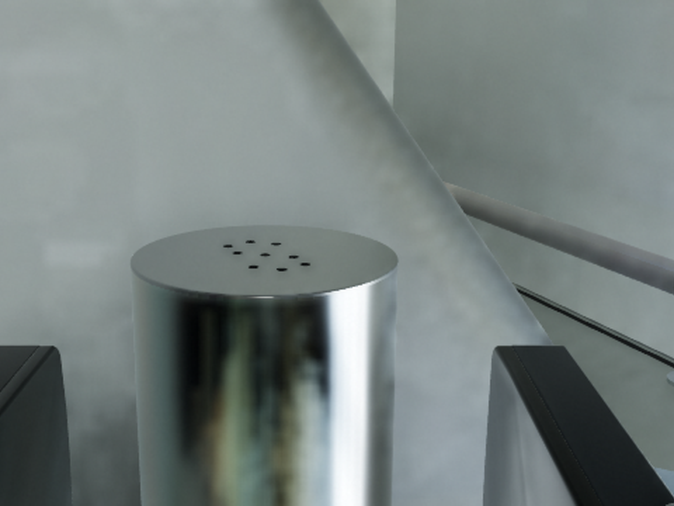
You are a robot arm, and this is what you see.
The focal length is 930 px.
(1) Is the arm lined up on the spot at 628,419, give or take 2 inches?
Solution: nope
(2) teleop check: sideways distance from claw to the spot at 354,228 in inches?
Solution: Measured left/right from the fingertips, the spot at 354,228 sits 0.5 inches to the right.
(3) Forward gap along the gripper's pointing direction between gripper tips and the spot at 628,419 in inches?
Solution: Projected onto the approach axis, the distance from the fingertips to the spot at 628,419 comes to 5.6 inches.
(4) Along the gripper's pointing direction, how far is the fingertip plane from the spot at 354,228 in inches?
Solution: The fingertips would draw even with the spot at 354,228 after a forward move of 3.7 inches.
